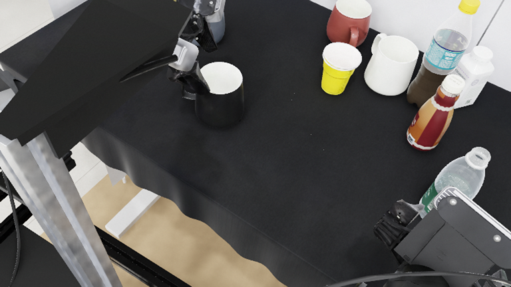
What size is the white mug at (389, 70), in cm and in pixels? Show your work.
Physical size ≈ 12.2 cm
Opposite edges: (382, 94), (399, 36)
Size in pixels = √((399 - 382)² + (94 - 36)²) = 60 px
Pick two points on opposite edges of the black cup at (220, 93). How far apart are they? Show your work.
Physical size ≈ 10.9 cm
Opposite edges: (195, 112), (242, 78)
Size in pixels = √((242 - 195)² + (112 - 78)²) = 58 px
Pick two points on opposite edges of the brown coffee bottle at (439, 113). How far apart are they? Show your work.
Physical size ≈ 5.4 cm
Opposite edges: (423, 104), (451, 120)
Size in pixels = √((451 - 423)² + (120 - 104)²) = 32 px
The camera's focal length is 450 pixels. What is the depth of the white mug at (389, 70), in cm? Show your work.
Depth = focal length · physical size / size in pixels = 450 · 12.2 / 60 = 91.5 cm
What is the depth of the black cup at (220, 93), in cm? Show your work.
Depth = focal length · physical size / size in pixels = 450 · 10.9 / 58 = 84.6 cm
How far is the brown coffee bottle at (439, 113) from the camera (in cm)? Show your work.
Depth = focal length · physical size / size in pixels = 450 · 5.4 / 32 = 75.9 cm
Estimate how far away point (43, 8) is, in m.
2.197
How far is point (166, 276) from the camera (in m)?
0.731
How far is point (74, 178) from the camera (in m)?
1.624
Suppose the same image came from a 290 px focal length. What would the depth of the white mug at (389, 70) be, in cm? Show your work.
Depth = focal length · physical size / size in pixels = 290 · 12.2 / 60 = 59.0 cm
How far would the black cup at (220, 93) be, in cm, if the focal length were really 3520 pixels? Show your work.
Depth = focal length · physical size / size in pixels = 3520 · 10.9 / 58 = 661.5 cm
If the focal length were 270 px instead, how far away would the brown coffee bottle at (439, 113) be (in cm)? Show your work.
Depth = focal length · physical size / size in pixels = 270 · 5.4 / 32 = 45.6 cm
